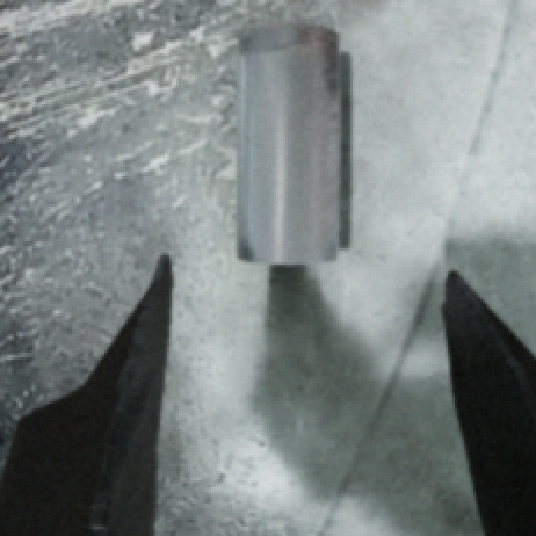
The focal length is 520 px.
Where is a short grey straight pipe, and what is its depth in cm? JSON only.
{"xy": [281, 203], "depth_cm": 11.2}
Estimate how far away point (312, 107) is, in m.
0.111
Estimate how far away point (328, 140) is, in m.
0.114
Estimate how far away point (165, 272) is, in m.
0.081
